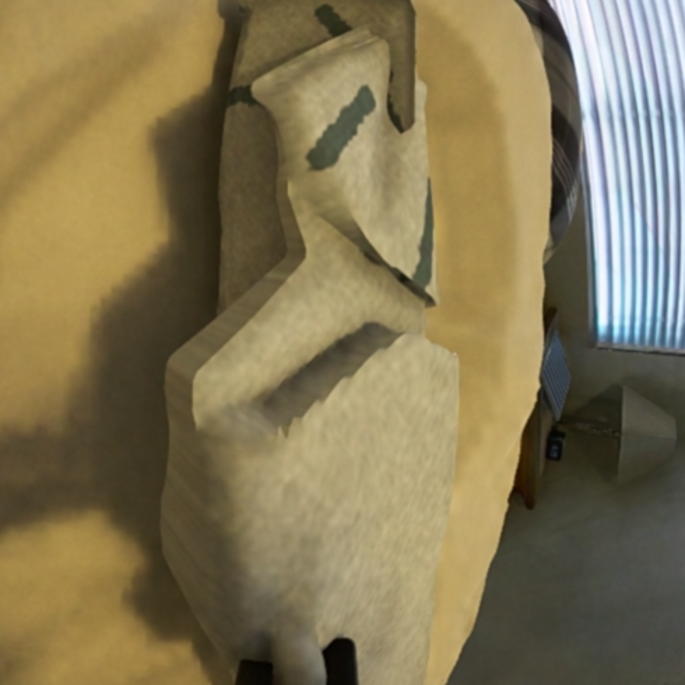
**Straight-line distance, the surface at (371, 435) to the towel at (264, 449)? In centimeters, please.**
2.2 cm.

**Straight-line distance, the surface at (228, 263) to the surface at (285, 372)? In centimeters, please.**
6.3 cm.

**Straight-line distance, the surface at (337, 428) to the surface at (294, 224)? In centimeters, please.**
4.2 cm.

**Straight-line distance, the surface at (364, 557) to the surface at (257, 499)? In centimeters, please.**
2.6 cm.

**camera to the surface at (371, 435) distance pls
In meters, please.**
0.082 m.

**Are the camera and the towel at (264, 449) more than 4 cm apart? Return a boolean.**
True

